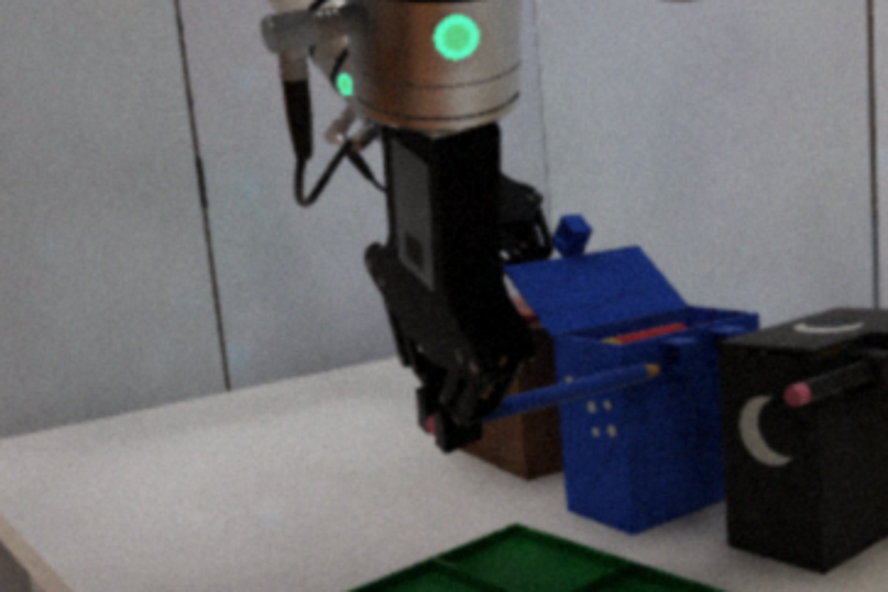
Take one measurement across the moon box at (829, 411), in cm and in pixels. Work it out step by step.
Actual span ≈ 12.6 cm
Endpoints: (825, 310), (837, 567)
Span in pixels = √((837 − 825)² + (567 − 310)²) = 257 px
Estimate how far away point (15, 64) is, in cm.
79.6
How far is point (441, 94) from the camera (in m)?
0.31
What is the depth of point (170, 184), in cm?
87.6
